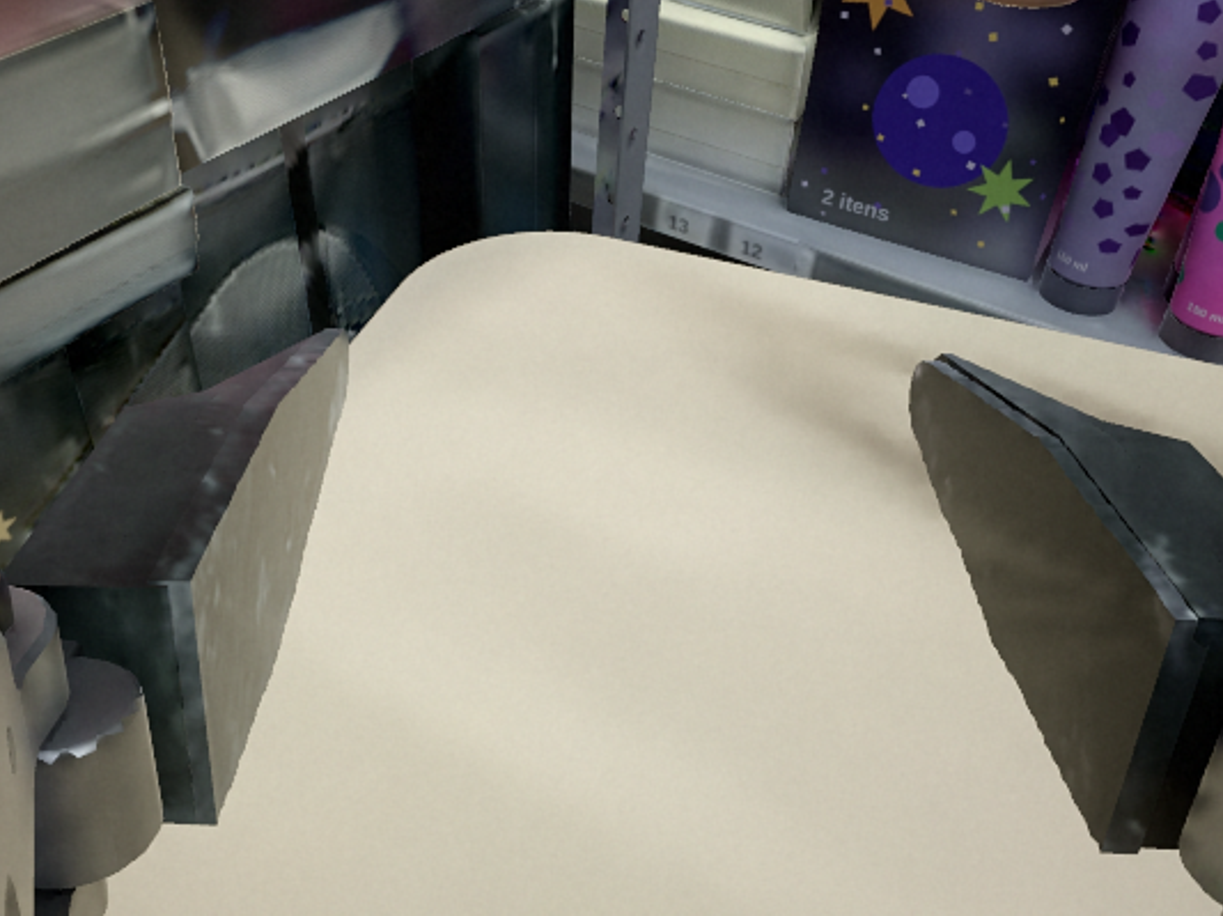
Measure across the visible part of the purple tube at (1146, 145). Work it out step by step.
Physical size ≈ 5.5 cm
Edge pixels: (1092, 119), (1181, 163)
Size in pixels = √((1181 - 1092)² + (163 - 119)²) = 99 px
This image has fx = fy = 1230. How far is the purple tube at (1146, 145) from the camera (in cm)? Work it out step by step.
Distance = focal length × physical size / size in pixels = 1230 × 5.5 / 99 = 68.3 cm
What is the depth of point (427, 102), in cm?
56.9
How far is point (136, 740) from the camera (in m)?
0.07
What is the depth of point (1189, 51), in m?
0.66
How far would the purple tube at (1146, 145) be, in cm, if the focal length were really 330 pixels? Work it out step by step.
Distance = focal length × physical size / size in pixels = 330 × 5.5 / 99 = 18.3 cm
